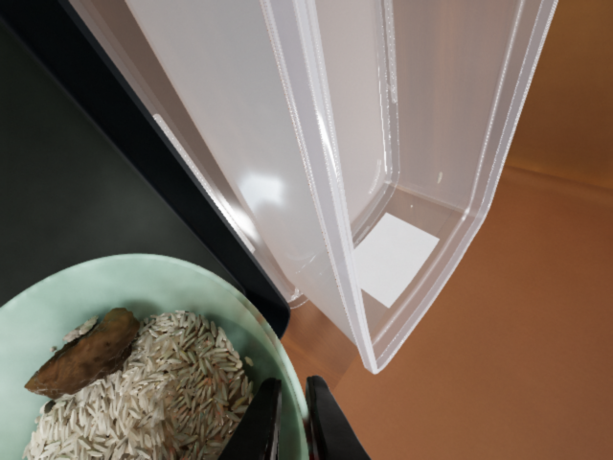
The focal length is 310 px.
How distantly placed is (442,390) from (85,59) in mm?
531

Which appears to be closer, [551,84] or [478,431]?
[478,431]

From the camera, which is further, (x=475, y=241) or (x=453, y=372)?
(x=475, y=241)

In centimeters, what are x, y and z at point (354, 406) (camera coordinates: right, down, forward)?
(7.5, 27.3, 47.9)

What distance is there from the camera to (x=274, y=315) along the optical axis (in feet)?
0.751

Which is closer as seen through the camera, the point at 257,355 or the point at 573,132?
the point at 257,355

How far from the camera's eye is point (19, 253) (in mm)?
126

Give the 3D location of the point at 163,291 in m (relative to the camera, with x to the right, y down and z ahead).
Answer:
(-0.053, 0.023, 0.114)

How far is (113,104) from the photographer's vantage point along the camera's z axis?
10.8cm

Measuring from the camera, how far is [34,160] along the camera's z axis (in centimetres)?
11.8

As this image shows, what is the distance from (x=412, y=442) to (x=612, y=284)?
374 mm

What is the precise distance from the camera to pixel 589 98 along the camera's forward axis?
452mm

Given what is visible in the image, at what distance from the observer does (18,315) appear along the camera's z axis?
0.100 metres

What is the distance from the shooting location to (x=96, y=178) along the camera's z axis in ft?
0.446

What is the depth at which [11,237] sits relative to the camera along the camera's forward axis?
0.122 metres
